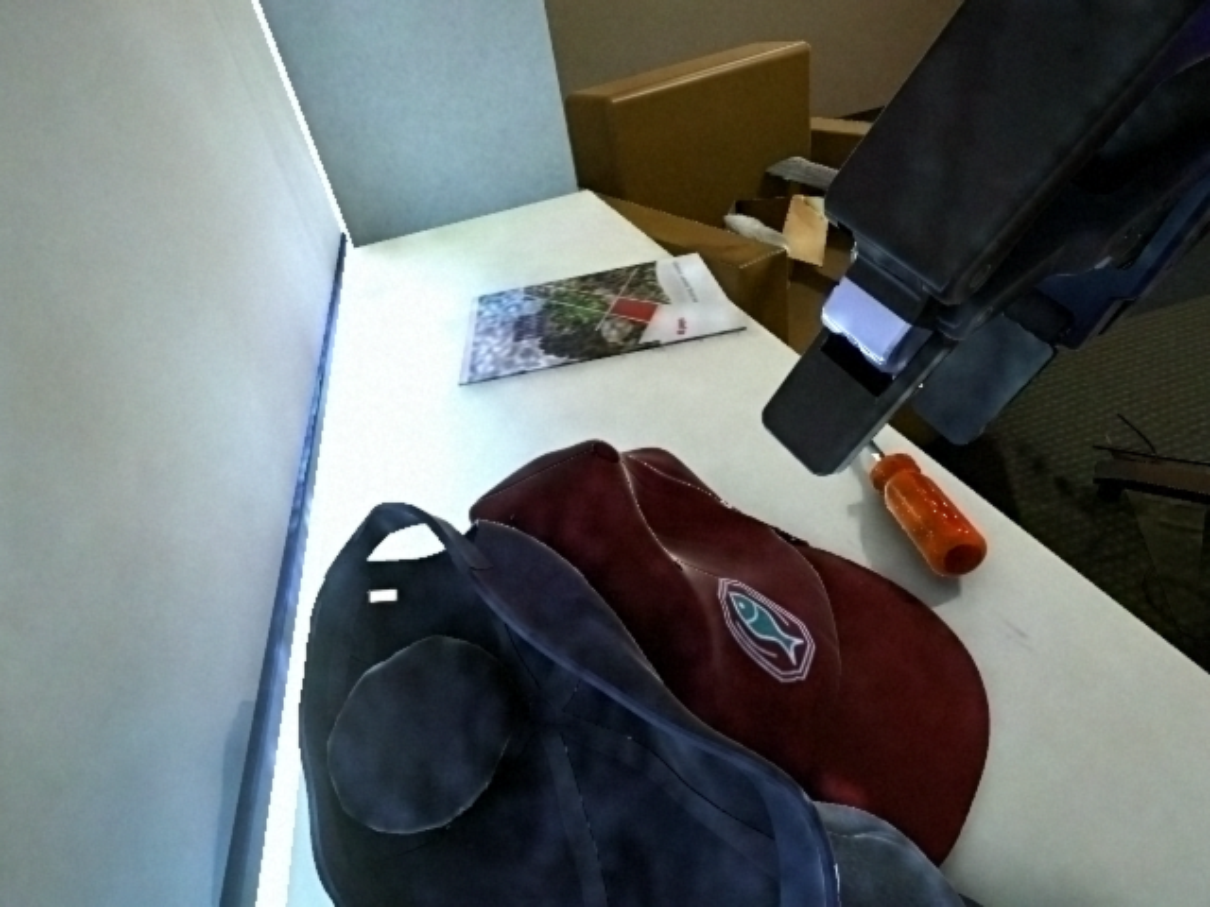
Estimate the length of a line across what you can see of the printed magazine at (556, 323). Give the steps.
Actual size ≈ 27.7 cm
Endpoints: (465, 342), (721, 291)
Size in the image = √((721 - 465)² + (342 - 291)²) = 261 px
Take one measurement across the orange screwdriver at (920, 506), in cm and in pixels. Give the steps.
Actual size ≈ 2.9 cm
Endpoints: (900, 525), (940, 489)
Size in the image = √((940 - 900)² + (525 - 489)²) = 54 px
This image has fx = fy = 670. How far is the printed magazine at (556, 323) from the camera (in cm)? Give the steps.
Distance from the camera = focal length · actual size / size in the image = 670 · 27.7 / 261 = 71.1 cm
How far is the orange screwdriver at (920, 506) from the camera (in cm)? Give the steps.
Distance from the camera = focal length · actual size / size in the image = 670 · 2.9 / 54 = 36.0 cm
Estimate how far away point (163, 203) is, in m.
0.38
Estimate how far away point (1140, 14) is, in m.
0.08
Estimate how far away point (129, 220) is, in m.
0.34
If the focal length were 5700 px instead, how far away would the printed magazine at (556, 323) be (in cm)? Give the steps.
Distance from the camera = focal length · actual size / size in the image = 5700 · 27.7 / 261 = 604.9 cm
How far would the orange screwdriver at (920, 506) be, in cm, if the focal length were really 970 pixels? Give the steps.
Distance from the camera = focal length · actual size / size in the image = 970 · 2.9 / 54 = 52.1 cm
